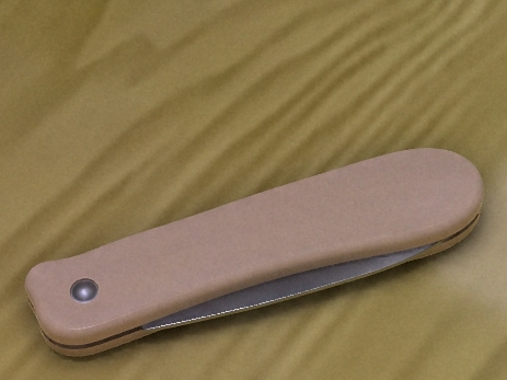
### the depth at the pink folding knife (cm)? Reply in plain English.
Depth: 27.4 cm.

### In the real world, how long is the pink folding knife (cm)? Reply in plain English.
9.9 cm or so.

